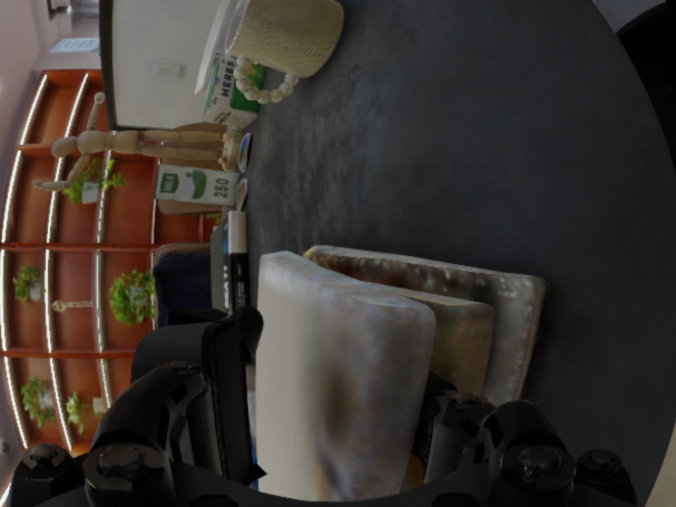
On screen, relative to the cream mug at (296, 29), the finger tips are lower.
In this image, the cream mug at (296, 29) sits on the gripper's left.
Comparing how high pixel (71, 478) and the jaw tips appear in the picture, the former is lower.
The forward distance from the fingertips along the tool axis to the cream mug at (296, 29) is 8.5 cm.
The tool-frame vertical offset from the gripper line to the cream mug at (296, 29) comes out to 24.5 cm up.
